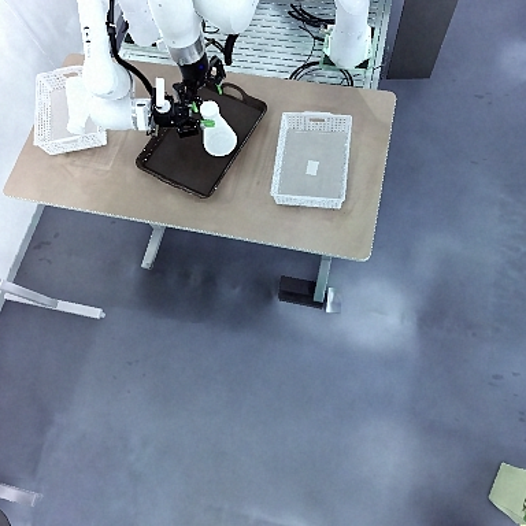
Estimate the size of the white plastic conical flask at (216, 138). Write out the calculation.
True size ≈ 10.0 cm
Edge pixels: (205, 147), (230, 128)
Size in pixels = sqrt((230 - 205)^2 + (147 - 128)^2) = 31 px
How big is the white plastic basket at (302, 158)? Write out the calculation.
True size ≈ 29.6 cm
Edge pixels: (306, 205), (315, 112)
Size in pixels = sqrt((315 - 306)^2 + (205 - 112)^2) = 93 px
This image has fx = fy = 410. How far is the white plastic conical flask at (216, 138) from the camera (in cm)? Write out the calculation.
Depth = focal length * true size / size in pixels = 410 * 10.0 / 31 = 132.3 cm
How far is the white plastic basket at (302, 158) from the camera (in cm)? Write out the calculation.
Depth = focal length * true size / size in pixels = 410 * 29.6 / 93 = 130.5 cm
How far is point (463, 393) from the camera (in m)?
1.86
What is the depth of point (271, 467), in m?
1.82
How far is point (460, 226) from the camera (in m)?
2.11
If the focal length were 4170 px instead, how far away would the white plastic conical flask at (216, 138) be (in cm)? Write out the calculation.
Depth = focal length * true size / size in pixels = 4170 * 10.0 / 31 = 1345.2 cm
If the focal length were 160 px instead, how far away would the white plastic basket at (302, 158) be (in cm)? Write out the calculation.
Depth = focal length * true size / size in pixels = 160 * 29.6 / 93 = 50.9 cm
